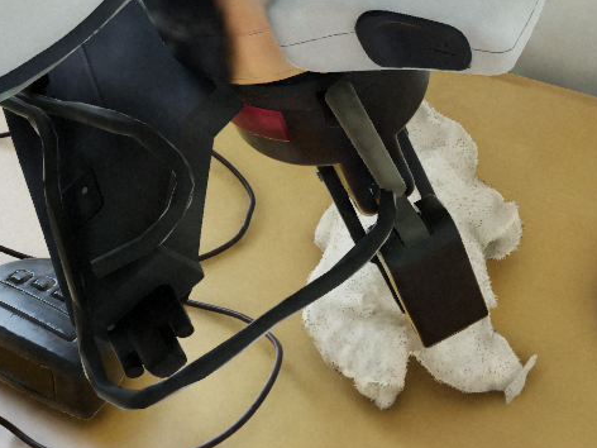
**Who is nearer to the camera, point column 75, row 370 or point column 51, row 120?**
Point column 51, row 120, I think.

**I want to know how far point column 221, row 308 is from the camera.**
I'd say 65.4 cm.

**Say the depth of point column 234, row 100.**
Around 37.3 cm.

**which one closer to camera, point column 258, row 66 or point column 544, row 179?**
The closer one is point column 258, row 66.

**how far between point column 234, row 100 and point column 588, row 8**
Somewhere around 46.5 cm.

